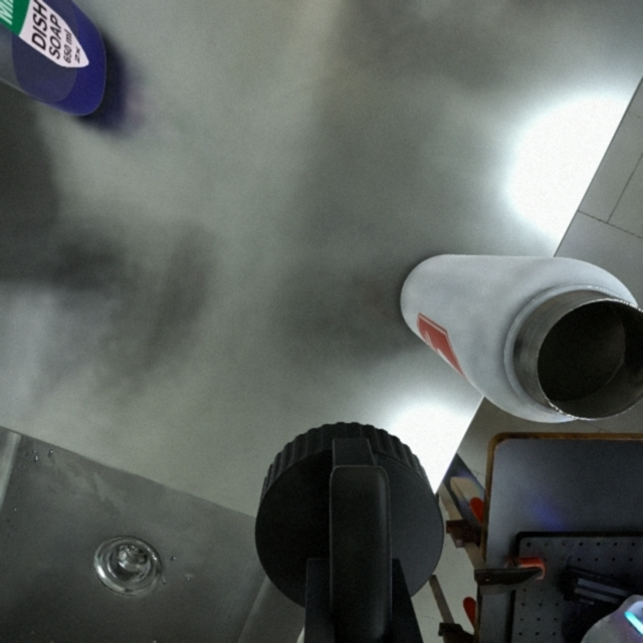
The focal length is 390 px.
[INFO] lens-to-white water bottle located at <543, 359> distance: 0.27 metres.
[INFO] shallower of the black lid located at <371, 482> and point <436, 114>: The black lid located at <371, 482>.
[INFO] farther one between point <410, 632> and point <269, 0>: Point <269, 0>.
[INFO] point <287, 529> distance to camera: 0.14 metres.
